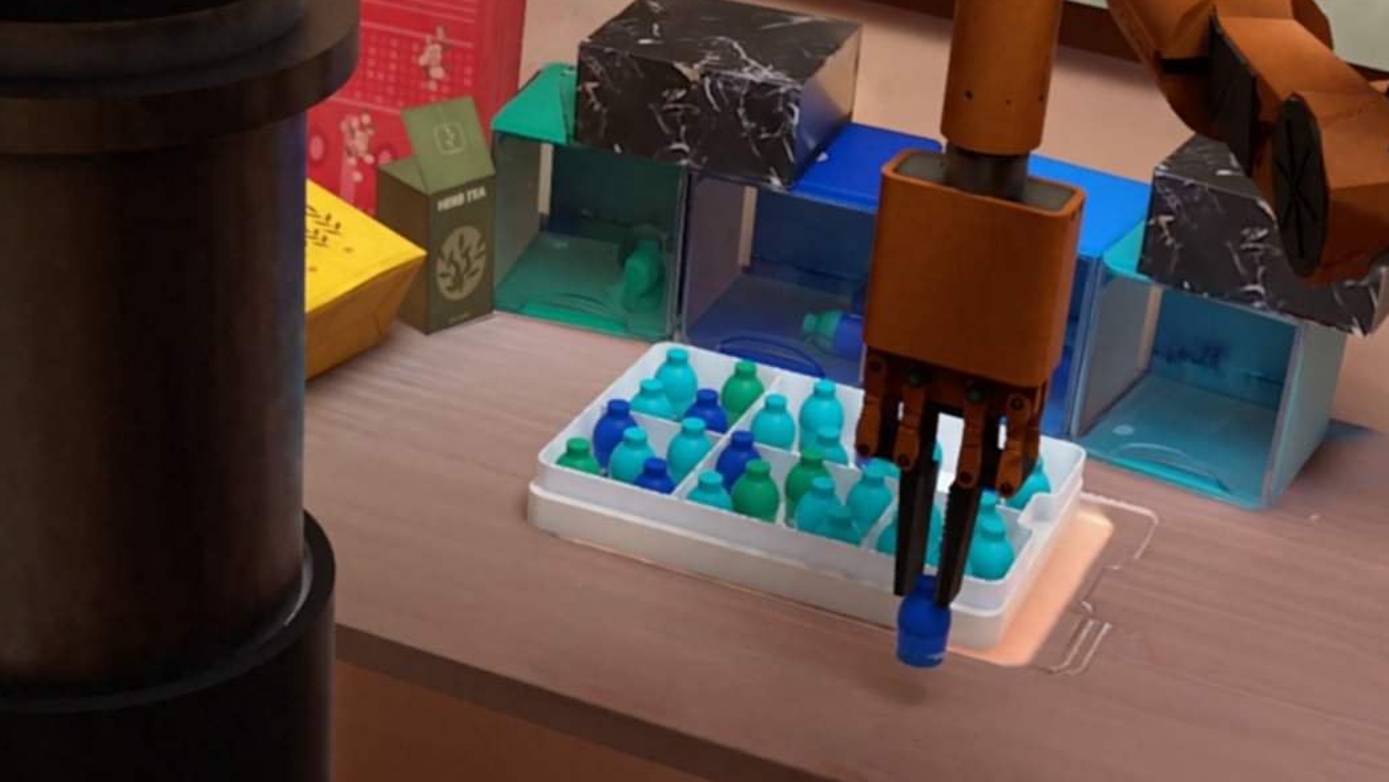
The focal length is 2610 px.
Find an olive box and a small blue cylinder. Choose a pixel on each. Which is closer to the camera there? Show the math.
Olive box: at (448, 229), depth ≈ 150.5 cm
Small blue cylinder: at (912, 639), depth ≈ 120.7 cm
Compare the depths: 120.7 < 150.5
Closer: small blue cylinder
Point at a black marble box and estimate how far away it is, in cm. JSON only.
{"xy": [683, 88], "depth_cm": 146.2}
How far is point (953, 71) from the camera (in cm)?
108.1
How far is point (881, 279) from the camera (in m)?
1.13
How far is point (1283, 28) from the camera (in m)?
0.85
